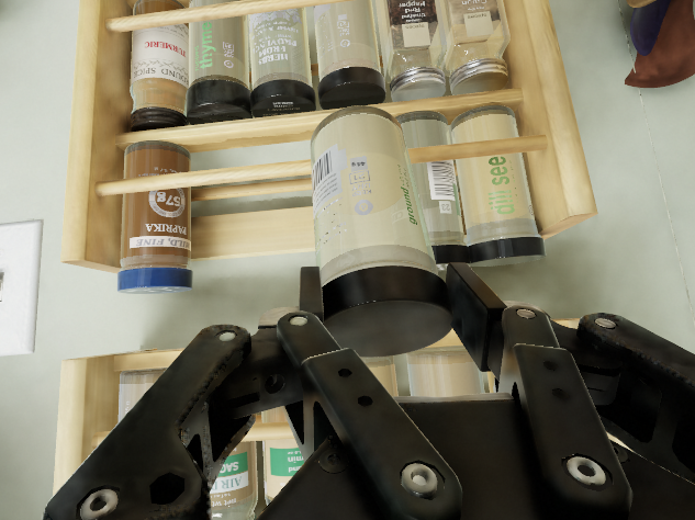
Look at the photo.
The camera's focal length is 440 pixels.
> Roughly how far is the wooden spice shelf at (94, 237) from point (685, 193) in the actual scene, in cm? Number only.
43.4
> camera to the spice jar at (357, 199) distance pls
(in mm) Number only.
171
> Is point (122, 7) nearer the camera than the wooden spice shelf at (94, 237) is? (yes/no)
No.
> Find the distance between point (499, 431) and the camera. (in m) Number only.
0.088
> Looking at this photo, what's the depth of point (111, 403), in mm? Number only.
289
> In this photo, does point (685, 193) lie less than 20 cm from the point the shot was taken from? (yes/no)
No.
